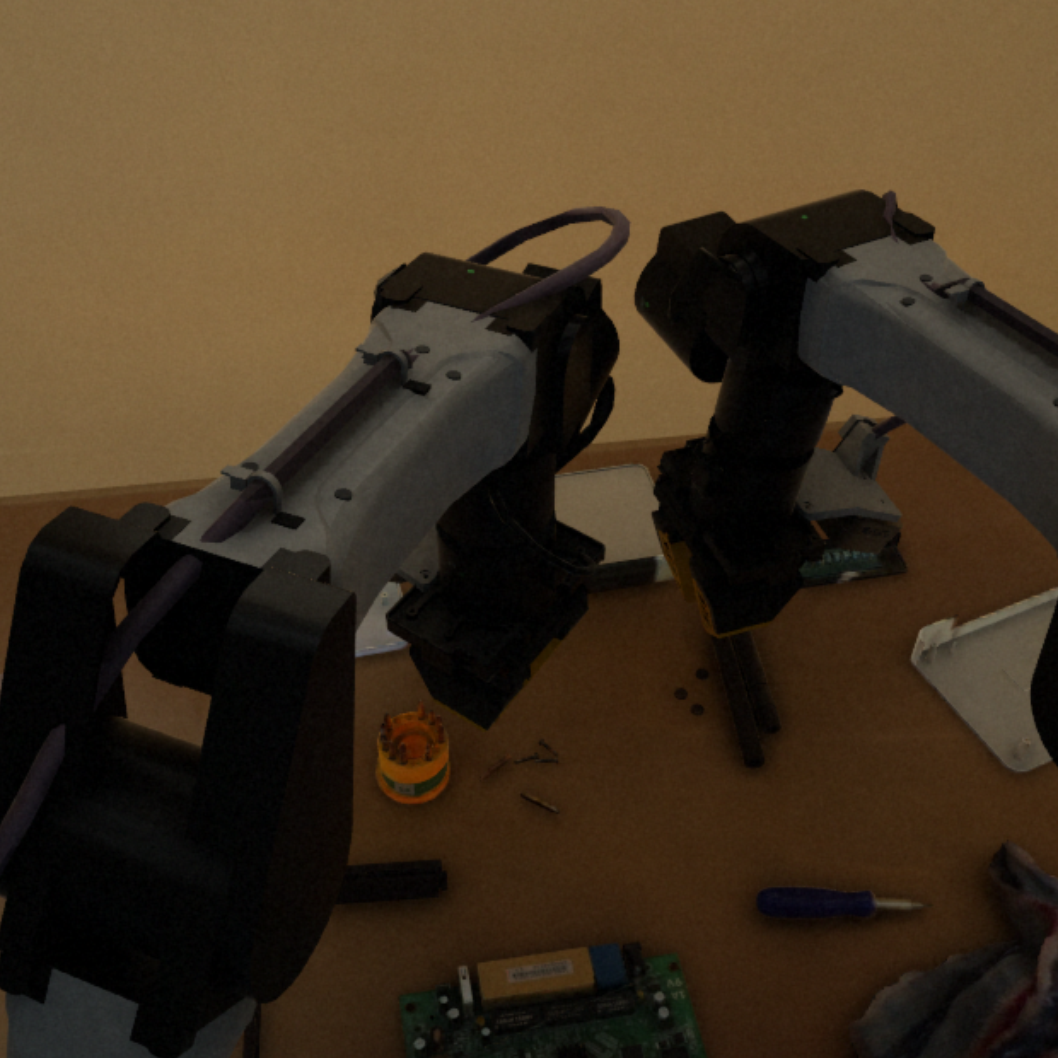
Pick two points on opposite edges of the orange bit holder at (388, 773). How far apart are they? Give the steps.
Actual size ≈ 5.4 cm
Edge pixels: (412, 711), (412, 803)
Size in the image = 803 − 711 = 92 px
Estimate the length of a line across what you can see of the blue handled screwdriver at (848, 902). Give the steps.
Actual size ≈ 9.2 cm
Edge pixels: (756, 902), (923, 902)
Size in the image = 923 − 756 = 167 px
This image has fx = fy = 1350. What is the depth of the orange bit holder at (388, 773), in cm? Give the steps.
Distance from the camera = focal length × actual size ÷ size in the image = 1350 × 5.4 ÷ 92 = 79.2 cm
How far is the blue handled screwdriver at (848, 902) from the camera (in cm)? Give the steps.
Distance from the camera = focal length × actual size ÷ size in the image = 1350 × 9.2 ÷ 167 = 74.4 cm
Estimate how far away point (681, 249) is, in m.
0.700
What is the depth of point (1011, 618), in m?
0.888
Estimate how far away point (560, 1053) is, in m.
0.679
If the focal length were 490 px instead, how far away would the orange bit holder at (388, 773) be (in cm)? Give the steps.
Distance from the camera = focal length × actual size ÷ size in the image = 490 × 5.4 ÷ 92 = 28.8 cm
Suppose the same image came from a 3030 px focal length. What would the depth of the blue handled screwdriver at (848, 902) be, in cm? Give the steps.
Distance from the camera = focal length × actual size ÷ size in the image = 3030 × 9.2 ÷ 167 = 166.9 cm
